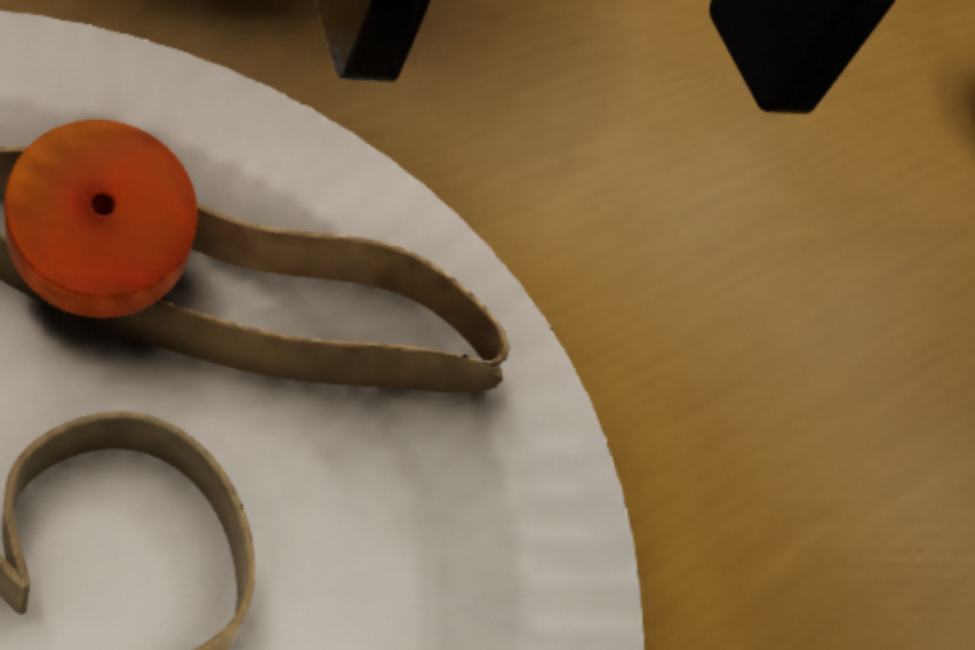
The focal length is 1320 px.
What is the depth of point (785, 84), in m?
0.169
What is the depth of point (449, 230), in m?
0.274
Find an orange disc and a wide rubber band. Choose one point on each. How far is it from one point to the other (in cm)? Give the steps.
Orange disc: at (137, 219), depth ~ 24.1 cm
Wide rubber band: at (172, 438), depth ~ 23.2 cm
Offset across the image ~ 4.0 cm
Depth offset = 24.1 - 23.2 = 0.9 cm
Straight-line distance = sqrt(offset across the image**2 + depth offset**2) = sqrt(4.0**2 + 0.9**2) = 4.1 cm
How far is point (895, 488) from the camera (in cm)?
29.3
